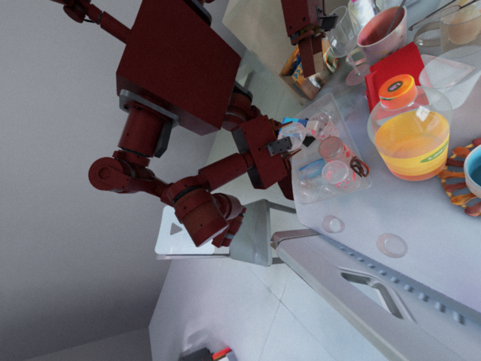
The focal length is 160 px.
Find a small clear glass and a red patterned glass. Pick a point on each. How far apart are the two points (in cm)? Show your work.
Small clear glass: at (392, 242), depth ≈ 34.4 cm
Red patterned glass: at (342, 176), depth ≈ 37.4 cm
Offset across the image ≈ 17.0 cm
Depth offset = 37.4 - 34.4 = 3.0 cm
Straight-line distance = √(offset across the image² + depth offset²) = √(17.0² + 3.0²) = 17.3 cm
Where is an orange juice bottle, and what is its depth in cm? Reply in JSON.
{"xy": [415, 123], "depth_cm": 19.9}
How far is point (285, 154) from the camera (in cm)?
39.8
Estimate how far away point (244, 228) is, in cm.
118.3
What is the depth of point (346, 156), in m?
0.421
